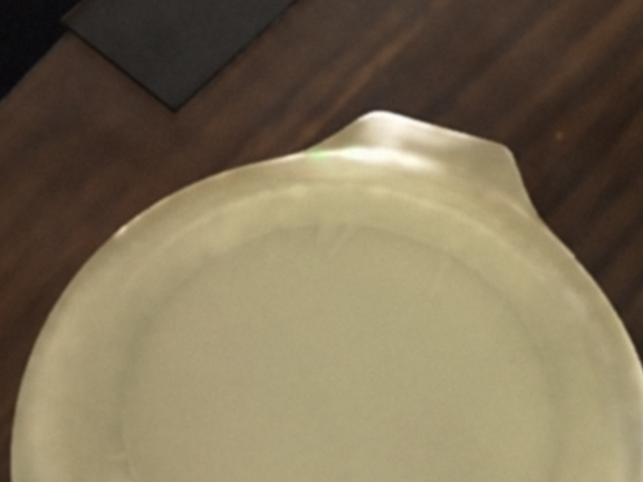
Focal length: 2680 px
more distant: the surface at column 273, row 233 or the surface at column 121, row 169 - the surface at column 121, row 169
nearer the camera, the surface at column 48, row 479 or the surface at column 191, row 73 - the surface at column 48, row 479
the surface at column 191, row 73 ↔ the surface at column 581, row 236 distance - 0.07m
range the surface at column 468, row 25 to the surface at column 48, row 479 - 0.18m
